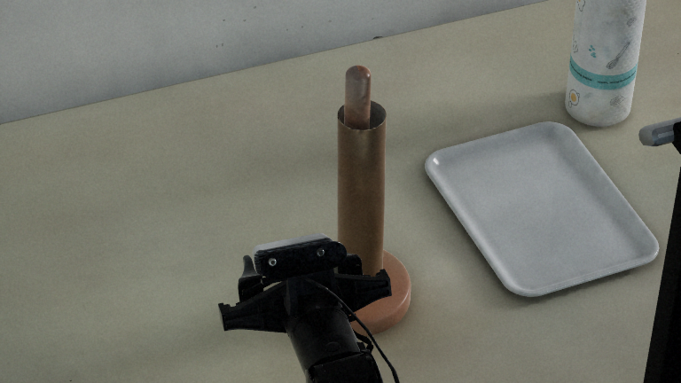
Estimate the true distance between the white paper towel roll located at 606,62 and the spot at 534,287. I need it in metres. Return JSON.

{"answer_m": 0.31}

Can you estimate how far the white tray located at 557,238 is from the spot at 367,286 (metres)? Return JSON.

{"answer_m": 0.45}

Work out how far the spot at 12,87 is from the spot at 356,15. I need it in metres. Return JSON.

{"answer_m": 0.44}

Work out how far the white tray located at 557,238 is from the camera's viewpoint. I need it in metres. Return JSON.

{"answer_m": 2.32}

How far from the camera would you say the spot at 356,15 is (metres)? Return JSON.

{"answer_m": 2.56}

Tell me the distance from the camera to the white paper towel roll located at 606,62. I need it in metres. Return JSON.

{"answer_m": 2.40}

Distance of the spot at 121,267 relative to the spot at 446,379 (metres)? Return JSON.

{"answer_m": 0.40}

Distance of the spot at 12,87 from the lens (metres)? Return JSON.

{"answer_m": 2.43}

